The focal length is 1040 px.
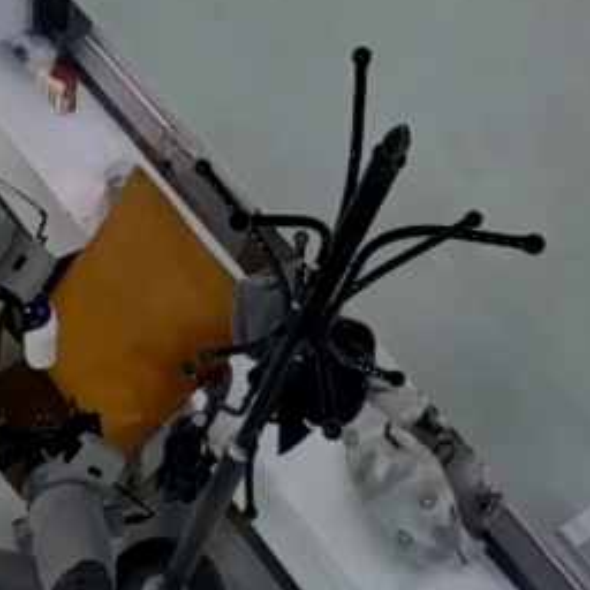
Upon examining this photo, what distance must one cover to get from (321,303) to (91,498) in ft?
1.167

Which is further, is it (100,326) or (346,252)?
(100,326)

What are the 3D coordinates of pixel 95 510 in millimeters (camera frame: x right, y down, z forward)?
(-229, 248, 1192)

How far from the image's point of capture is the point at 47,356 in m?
1.449

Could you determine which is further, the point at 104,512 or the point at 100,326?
the point at 100,326

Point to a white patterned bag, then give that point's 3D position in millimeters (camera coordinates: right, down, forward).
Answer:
[411, 492], at (222, 388, 2156)

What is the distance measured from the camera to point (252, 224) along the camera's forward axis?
1.016 m

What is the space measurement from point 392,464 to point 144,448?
0.501 metres

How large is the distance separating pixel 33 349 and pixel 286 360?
350 millimetres

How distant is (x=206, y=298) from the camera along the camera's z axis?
2.019 m

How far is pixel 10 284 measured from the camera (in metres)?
1.168

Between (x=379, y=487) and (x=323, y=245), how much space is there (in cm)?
113.1

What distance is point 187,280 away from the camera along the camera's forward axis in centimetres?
202.8

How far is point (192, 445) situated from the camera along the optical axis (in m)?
1.774

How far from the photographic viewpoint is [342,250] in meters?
1.170

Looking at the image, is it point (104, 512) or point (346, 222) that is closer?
point (346, 222)

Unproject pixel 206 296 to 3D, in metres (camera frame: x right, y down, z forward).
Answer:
(-0.172, 0.003, 2.018)

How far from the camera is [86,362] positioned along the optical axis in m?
2.165
